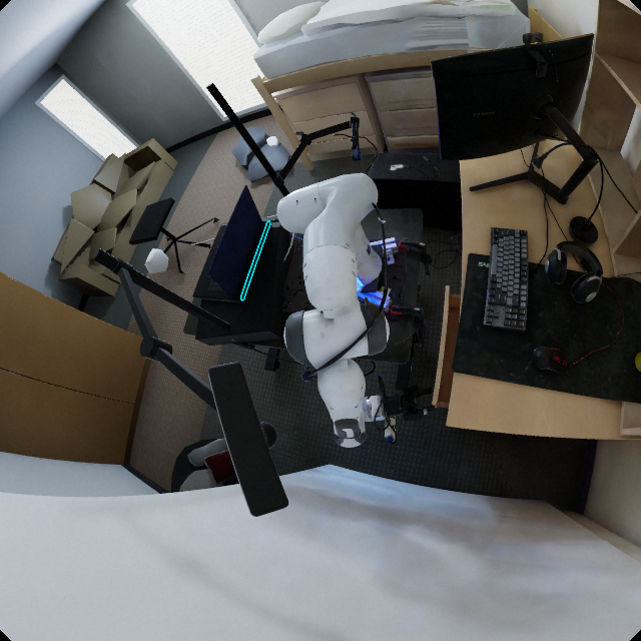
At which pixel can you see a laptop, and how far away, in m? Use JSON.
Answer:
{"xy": [222, 275], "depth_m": 0.987}

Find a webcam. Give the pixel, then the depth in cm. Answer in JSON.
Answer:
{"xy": [539, 72], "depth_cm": 50.2}

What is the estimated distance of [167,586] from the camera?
0.270 m

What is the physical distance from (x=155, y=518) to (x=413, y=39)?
2.258 meters

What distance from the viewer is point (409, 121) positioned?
181.7 centimetres

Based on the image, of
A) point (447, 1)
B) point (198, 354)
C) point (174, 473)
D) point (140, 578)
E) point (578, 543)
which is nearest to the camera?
point (140, 578)

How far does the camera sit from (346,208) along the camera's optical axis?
2.068 feet

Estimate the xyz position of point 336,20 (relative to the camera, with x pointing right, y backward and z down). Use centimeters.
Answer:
(8.8, -115.0, -170.4)

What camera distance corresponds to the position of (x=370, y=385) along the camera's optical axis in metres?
1.672

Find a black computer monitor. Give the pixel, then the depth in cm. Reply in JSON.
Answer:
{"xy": [494, 85], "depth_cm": 57.9}

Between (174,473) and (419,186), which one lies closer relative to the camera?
(419,186)

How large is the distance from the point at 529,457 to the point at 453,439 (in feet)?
1.434

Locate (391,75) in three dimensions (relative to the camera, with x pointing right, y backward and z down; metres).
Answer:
(0.450, -1.485, -1.559)

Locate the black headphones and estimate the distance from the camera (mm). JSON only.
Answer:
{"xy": [578, 290], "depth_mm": 678}

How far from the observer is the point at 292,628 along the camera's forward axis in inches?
10.00

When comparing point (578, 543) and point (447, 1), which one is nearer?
point (578, 543)

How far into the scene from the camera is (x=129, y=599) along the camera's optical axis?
21.0 cm

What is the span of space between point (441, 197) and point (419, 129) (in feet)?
2.546

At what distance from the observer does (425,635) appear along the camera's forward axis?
0.816ft

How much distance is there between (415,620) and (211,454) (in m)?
1.639

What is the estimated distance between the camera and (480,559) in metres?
0.508
